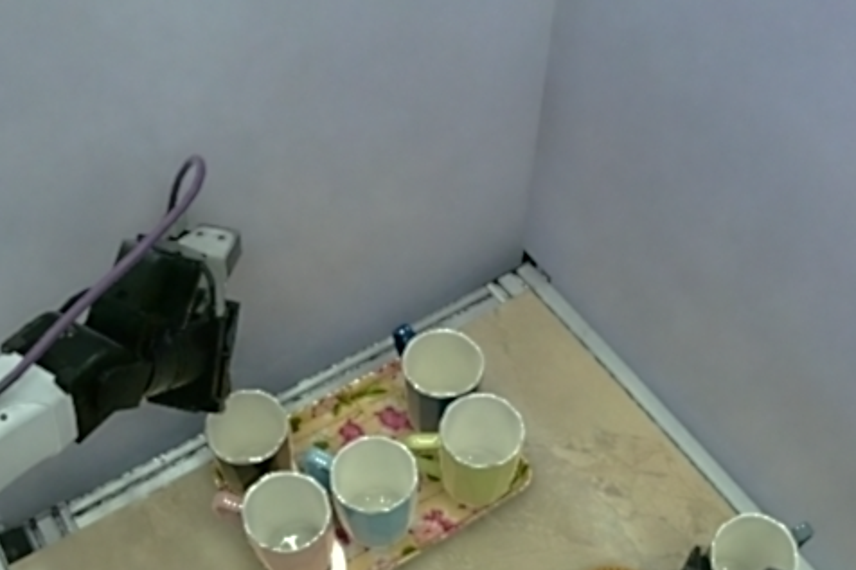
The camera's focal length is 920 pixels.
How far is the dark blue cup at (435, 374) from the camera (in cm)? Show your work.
True size ≈ 8.6 cm
Edges: (403, 381), (485, 364)
Size in the image = sqrt((485 - 403)^2 + (381 - 364)^2) = 84 px
Depth = focal length * true size / size in the image = 920 * 8.6 / 84 = 94.2 cm
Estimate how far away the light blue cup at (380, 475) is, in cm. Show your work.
True size ≈ 8.8 cm
Edges: (336, 507), (411, 454)
Size in the image = sqrt((411 - 336)^2 + (507 - 454)^2) = 92 px
Depth = focal length * true size / size in the image = 920 * 8.8 / 92 = 88.0 cm
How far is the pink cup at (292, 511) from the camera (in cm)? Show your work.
True size ≈ 8.6 cm
Edges: (253, 548), (320, 485)
Size in the image = sqrt((320 - 253)^2 + (548 - 485)^2) = 92 px
Depth = focal length * true size / size in the image = 920 * 8.6 / 92 = 86.0 cm
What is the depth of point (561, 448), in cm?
100.0
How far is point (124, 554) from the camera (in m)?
0.909
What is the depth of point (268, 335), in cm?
100.6
